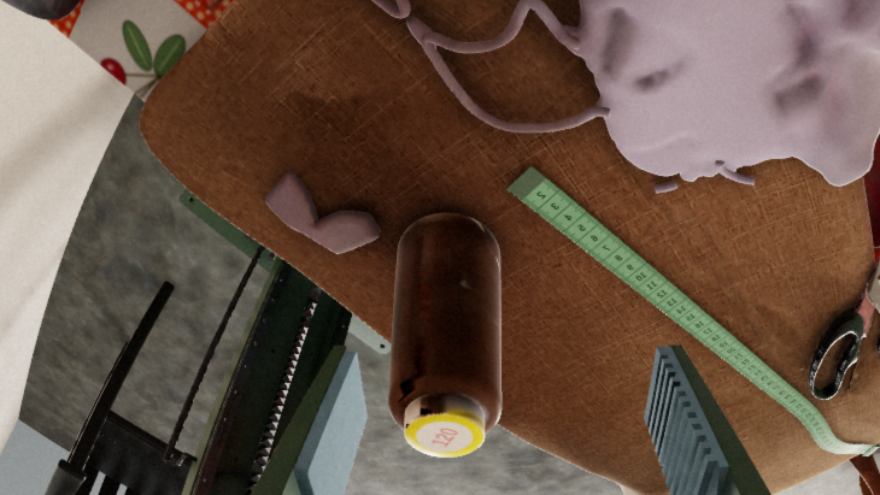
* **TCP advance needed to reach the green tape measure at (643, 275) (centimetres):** 15.8
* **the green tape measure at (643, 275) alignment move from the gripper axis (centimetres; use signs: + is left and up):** (-7.9, -3.8)
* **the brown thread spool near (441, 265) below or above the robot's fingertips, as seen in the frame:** above
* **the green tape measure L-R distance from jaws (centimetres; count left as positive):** -7.9
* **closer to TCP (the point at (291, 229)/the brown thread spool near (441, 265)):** brown thread spool near (441, 265)
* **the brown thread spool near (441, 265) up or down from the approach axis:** down
